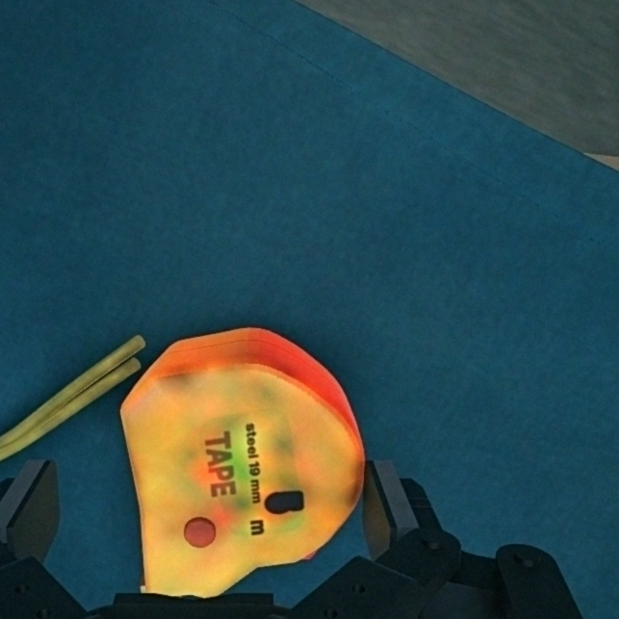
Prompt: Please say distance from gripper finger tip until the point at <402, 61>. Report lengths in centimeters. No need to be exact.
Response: 13

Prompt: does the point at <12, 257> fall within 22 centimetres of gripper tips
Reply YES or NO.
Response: YES

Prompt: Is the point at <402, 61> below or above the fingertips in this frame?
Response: above

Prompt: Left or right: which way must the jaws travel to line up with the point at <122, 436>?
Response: left

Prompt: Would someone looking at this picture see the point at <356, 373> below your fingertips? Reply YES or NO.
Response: NO

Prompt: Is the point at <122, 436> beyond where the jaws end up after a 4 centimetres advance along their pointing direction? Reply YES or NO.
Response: NO

